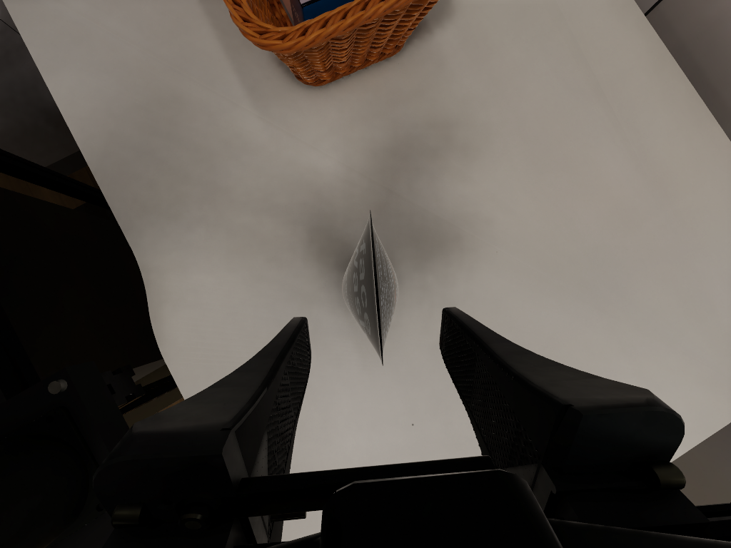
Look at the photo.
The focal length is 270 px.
is the spot at pixel x=235, y=108 behind the dark gray squeeze tube at x=366, y=287 depth-wise
True or false?
True
Which is at less depth: the spot at pixel x=672, y=369 or the spot at pixel x=33, y=404?
The spot at pixel x=33, y=404
How far is it from the spot at pixel x=220, y=89 over to the dark gray squeeze tube at x=366, y=287, in inches? Round it.
11 in
Is the spot at pixel x=220, y=89 nearer to the point the photo was taken from than the spot at pixel x=525, y=435? True or false?
False
does the spot at pixel x=402, y=57 sit further than 18 in away from the lens
True or false?
False
How far is the spot at pixel x=74, y=67 from where the picture was taken, in inches? Round it.
11 in
